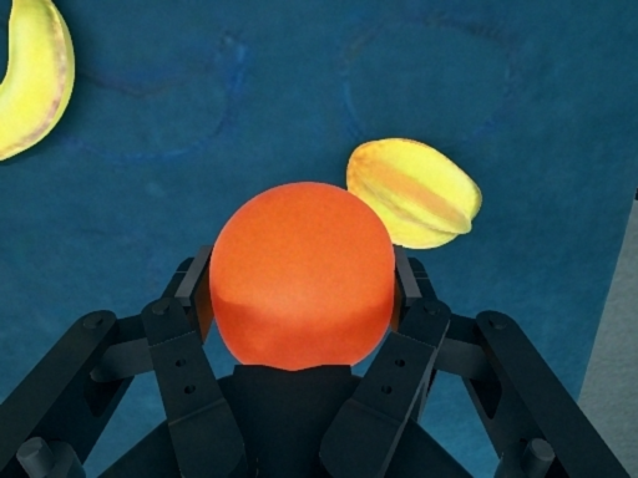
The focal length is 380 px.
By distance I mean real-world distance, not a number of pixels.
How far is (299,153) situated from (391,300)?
0.169m

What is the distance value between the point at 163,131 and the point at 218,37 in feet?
0.246

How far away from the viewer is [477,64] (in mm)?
246

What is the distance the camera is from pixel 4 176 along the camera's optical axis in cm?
28.4

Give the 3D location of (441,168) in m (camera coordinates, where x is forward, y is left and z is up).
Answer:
(0.235, -0.077, 0.044)

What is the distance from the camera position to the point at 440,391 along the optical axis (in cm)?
40.7

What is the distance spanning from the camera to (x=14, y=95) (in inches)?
8.78

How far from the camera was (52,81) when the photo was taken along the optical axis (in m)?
0.224

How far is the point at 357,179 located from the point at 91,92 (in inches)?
7.44

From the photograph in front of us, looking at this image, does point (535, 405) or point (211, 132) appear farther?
point (211, 132)

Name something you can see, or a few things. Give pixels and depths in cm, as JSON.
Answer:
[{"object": "orange", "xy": [330, 283], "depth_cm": 11.6}, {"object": "yellow star fruit", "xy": [406, 204], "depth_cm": 22.7}]

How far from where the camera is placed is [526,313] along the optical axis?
352mm

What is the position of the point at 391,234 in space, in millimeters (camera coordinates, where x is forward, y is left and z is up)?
(260, -51, 3)

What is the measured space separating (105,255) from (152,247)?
0.043 m

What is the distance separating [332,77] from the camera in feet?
0.820

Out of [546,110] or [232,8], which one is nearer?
[232,8]

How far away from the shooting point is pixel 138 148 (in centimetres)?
27.4

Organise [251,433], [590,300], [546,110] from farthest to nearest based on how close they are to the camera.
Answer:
[590,300] > [546,110] > [251,433]
